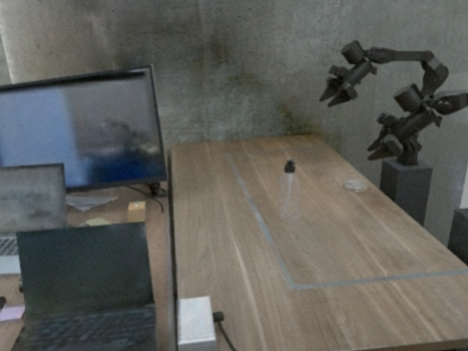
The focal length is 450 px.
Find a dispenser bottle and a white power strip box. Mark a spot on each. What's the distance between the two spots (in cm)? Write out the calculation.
Dispenser bottle: pixel (293, 195), depth ≈ 133.5 cm
White power strip box: pixel (198, 328), depth ≈ 87.4 cm
Offset in the image plane ≈ 37.2 cm
Depth offset = 133.5 − 87.4 = 46.1 cm
Straight-line distance = √(offset in the image plane² + depth offset²) = √(37.2² + 46.1²) = 59.2 cm
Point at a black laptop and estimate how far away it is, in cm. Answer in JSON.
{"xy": [57, 341], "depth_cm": 95.4}
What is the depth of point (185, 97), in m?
2.114
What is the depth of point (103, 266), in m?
1.066
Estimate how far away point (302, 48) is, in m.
2.085
